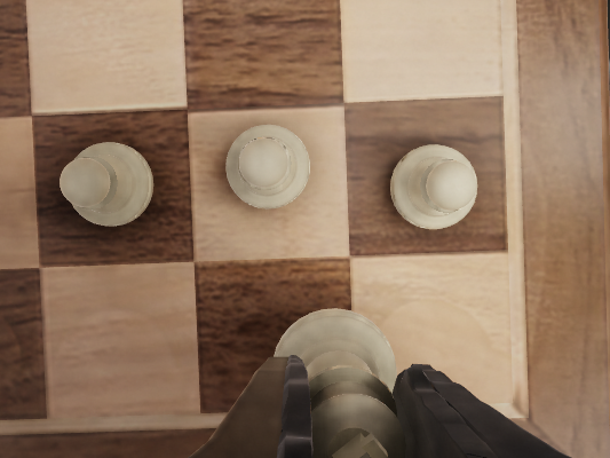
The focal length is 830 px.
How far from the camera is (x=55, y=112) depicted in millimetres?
159

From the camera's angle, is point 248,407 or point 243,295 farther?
point 243,295

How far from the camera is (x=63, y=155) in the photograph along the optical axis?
0.524 feet

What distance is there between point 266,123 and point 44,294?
0.180ft

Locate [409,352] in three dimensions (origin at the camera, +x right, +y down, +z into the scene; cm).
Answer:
(2.0, 2.4, 16.1)

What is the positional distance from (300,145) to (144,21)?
39mm

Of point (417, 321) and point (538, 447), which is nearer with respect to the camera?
point (538, 447)

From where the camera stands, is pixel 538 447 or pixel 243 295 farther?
pixel 243 295

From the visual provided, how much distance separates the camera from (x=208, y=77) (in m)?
0.16

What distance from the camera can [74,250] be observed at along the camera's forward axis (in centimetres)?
16.0

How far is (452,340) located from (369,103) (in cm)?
4.9

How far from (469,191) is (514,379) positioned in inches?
1.79

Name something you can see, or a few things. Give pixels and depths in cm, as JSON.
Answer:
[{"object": "white pawn", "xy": [266, 151], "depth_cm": 13.5}]

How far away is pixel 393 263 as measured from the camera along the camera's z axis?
0.527ft

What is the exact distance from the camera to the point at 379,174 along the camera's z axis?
160mm

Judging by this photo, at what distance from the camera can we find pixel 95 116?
0.523ft

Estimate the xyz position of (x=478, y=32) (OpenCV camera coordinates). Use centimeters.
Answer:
(3.3, -3.8, 15.9)

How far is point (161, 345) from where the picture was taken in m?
0.16
